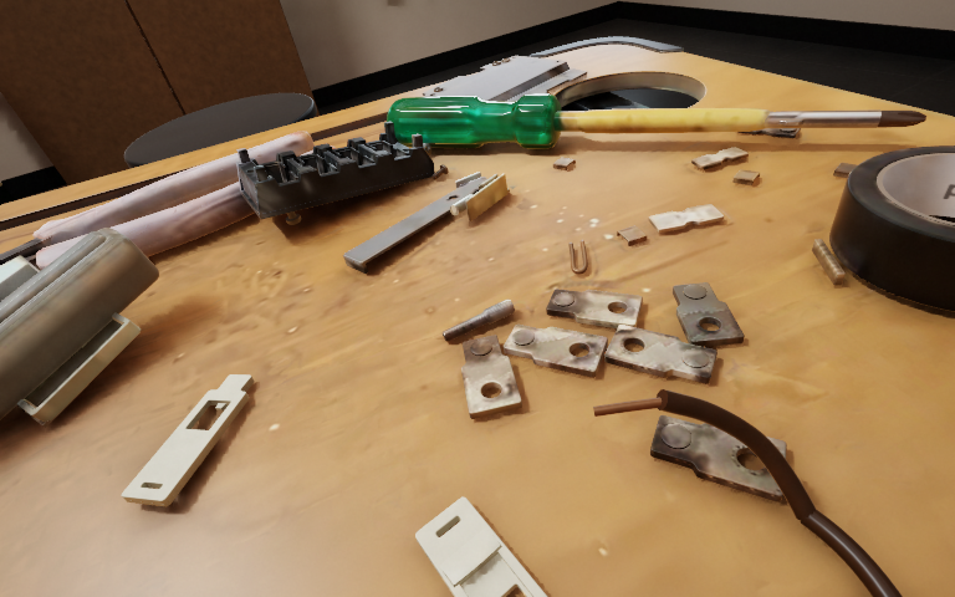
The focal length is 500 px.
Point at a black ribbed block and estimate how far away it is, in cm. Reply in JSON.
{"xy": [317, 177], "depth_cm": 20.2}
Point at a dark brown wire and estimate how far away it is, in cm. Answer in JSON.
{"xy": [807, 516], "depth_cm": 8.7}
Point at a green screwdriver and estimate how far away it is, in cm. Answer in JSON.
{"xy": [542, 126], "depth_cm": 22.2}
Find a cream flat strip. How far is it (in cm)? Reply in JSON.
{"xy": [180, 459], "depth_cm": 11.9}
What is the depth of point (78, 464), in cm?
13.0
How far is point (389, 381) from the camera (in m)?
0.135
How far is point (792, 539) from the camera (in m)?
0.089
